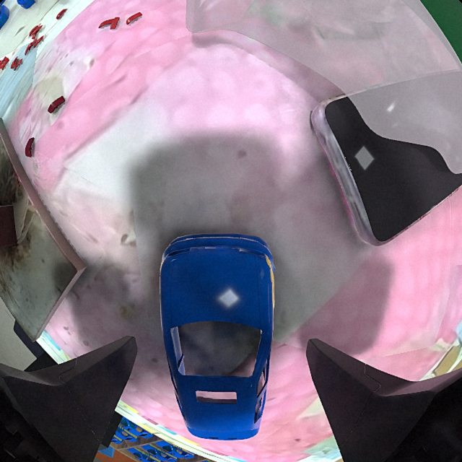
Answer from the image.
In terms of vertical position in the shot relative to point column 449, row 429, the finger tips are further up.
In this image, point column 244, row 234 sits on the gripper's right.
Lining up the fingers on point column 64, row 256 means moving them 86mm left and 44mm up.
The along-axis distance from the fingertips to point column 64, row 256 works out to 7mm.
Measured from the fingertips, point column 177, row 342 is 26mm away.
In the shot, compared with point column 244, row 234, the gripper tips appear lower.
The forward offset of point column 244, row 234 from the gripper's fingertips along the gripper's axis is 12mm.
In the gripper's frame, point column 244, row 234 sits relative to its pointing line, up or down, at 55mm up.
